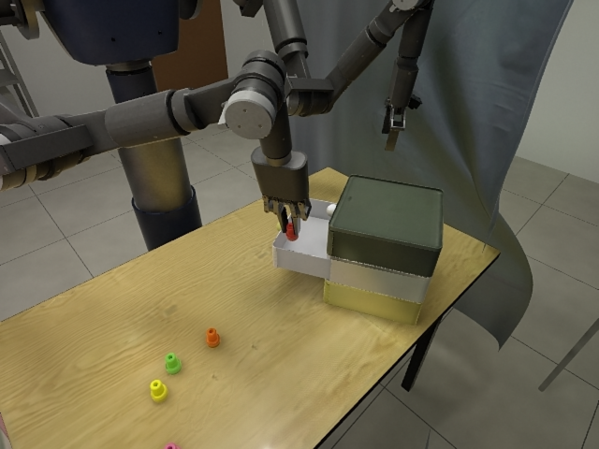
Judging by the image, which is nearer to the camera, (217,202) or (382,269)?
(382,269)

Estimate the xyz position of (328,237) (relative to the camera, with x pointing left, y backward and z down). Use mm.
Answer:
(-55, -665, 24)

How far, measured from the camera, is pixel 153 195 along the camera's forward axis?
0.945 meters

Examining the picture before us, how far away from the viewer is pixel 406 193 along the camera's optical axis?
2.441 ft

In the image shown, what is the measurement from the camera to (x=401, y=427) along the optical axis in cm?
127.7

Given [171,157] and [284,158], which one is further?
[171,157]

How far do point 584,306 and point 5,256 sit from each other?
298.5cm

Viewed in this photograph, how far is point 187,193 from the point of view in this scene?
1.012 meters

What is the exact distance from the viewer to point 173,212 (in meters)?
0.984

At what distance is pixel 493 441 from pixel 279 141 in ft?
4.413

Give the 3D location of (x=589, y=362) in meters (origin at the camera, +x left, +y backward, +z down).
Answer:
(-1.207, -1.486, 0.575)

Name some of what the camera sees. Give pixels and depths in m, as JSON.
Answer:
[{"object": "yellow stepped cylinder", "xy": [157, 389], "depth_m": 0.592}, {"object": "drawer cabinet", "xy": [372, 244], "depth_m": 0.639}, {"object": "green stepped cylinder", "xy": [175, 364], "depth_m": 0.641}]

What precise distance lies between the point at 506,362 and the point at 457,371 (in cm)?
22.6

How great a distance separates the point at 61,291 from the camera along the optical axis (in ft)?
5.744

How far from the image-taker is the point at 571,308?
170.7 centimetres

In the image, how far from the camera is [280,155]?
53.2 cm

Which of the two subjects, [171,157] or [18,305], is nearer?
[171,157]

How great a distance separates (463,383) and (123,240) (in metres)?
1.860
